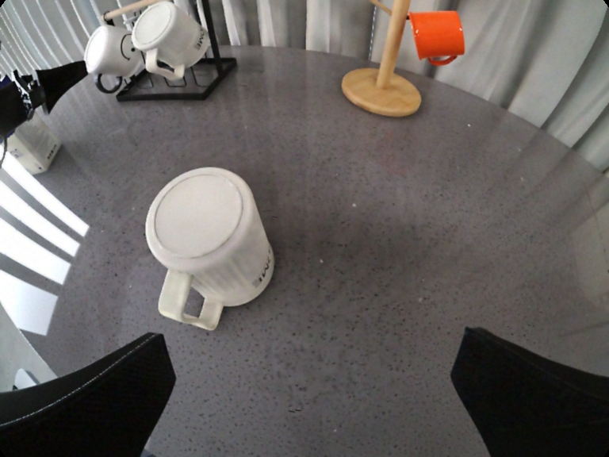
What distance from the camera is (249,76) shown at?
390mm

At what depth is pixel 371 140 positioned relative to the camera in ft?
1.04

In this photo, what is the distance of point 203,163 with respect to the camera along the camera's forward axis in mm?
296

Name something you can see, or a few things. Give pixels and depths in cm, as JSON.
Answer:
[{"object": "wooden mug tree", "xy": [365, 91], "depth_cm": 34.8}, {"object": "white mug", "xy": [207, 229], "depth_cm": 14.6}, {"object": "cup rack", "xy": [222, 60], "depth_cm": 41.0}, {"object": "orange mug", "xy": [438, 26], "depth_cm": 22.1}]

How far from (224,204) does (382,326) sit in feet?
0.55

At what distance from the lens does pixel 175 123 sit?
335mm

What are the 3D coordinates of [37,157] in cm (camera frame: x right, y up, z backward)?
(-48.4, 12.9, -27.8)

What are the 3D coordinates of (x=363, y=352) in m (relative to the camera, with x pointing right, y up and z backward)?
(0.051, -0.107, -0.202)

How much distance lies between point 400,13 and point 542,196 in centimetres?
34.5

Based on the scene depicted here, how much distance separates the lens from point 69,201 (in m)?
0.27

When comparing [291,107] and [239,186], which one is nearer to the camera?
[239,186]

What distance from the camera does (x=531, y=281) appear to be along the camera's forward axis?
22.6cm

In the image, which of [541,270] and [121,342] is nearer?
[121,342]

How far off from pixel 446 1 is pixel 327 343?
1.912 ft

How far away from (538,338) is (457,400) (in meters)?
0.13

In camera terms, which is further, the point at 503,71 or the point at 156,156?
the point at 503,71

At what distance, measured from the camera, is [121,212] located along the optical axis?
0.26 m

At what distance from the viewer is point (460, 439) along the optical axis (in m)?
0.15
